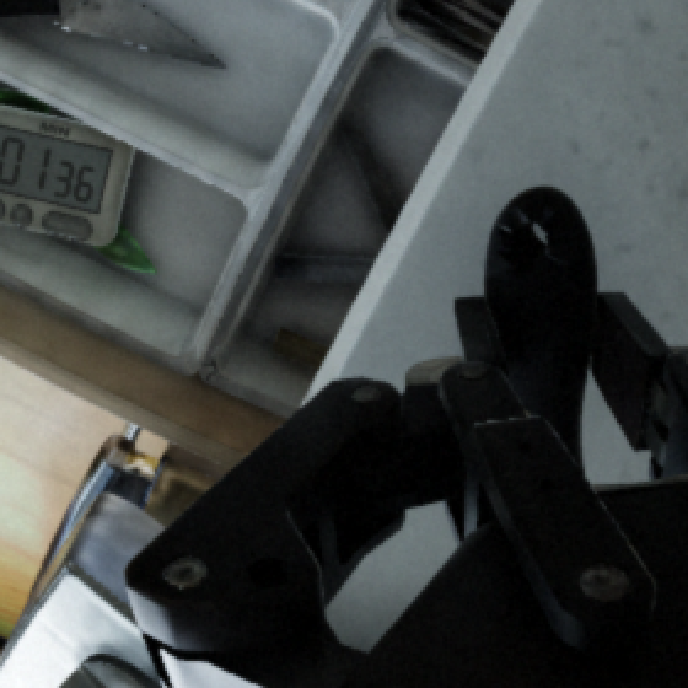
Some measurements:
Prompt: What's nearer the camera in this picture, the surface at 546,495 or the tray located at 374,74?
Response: the surface at 546,495

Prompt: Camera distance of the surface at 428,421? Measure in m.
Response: around 0.122 meters

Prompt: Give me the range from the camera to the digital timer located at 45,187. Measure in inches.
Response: around 13.3 inches

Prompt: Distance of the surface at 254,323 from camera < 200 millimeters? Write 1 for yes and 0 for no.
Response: 0

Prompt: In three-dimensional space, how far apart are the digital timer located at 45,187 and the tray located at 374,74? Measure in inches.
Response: around 6.9 inches

